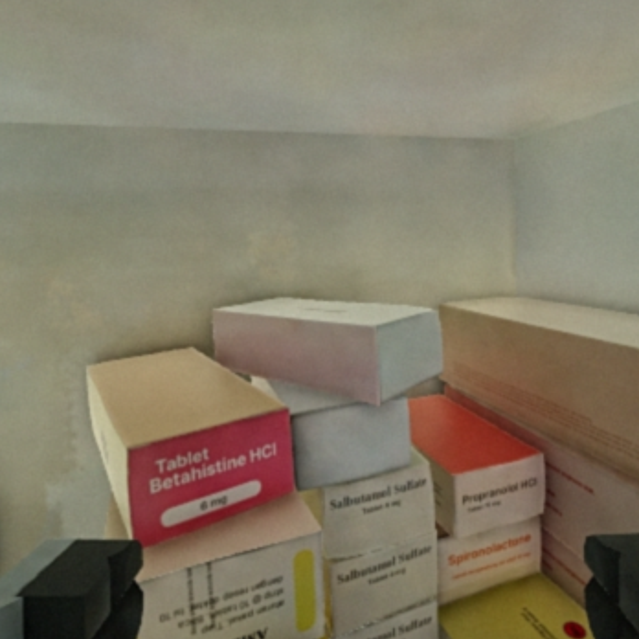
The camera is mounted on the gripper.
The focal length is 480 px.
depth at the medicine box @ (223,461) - 17.3 cm
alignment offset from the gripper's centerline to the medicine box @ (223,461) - left: 4.9 cm / down: 1.6 cm
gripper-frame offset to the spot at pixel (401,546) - right: 2.0 cm / down: 7.5 cm / forward: 14.3 cm
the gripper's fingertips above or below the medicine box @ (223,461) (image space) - below
